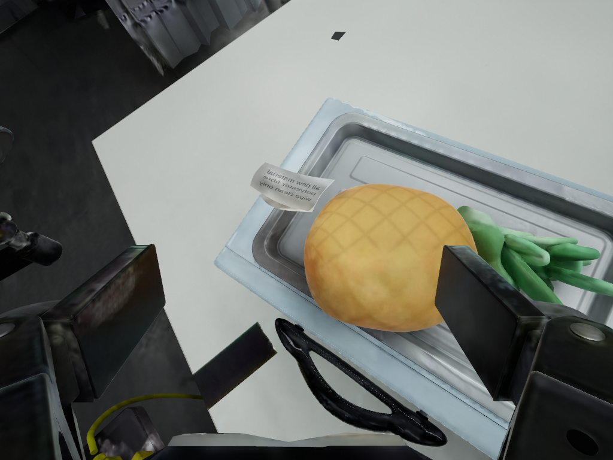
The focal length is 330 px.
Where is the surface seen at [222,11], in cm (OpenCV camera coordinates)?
(-42.2, -110.7, 168.4)

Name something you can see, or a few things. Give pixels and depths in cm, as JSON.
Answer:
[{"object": "light blue machine", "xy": [289, 300], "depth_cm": 24.1}]

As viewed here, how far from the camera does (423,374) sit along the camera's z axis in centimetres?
20.5

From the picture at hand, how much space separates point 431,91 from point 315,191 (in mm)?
413

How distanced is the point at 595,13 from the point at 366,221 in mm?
612

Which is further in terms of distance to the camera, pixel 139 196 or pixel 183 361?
pixel 183 361

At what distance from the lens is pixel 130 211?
57.4cm

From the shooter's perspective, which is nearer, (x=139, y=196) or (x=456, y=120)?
(x=456, y=120)

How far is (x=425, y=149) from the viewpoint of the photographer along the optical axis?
0.836ft

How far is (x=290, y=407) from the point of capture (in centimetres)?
40.3

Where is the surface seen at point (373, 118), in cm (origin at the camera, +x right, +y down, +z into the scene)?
(5.6, -9.2, 27.5)

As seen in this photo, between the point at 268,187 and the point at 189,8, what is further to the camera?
the point at 189,8

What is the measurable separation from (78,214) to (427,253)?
1.911 metres

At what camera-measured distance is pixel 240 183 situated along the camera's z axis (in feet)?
1.774

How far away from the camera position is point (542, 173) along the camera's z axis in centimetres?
23.0

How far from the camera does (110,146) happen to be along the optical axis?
0.646 meters

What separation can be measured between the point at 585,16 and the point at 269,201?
1.995ft

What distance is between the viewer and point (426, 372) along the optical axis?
0.204m
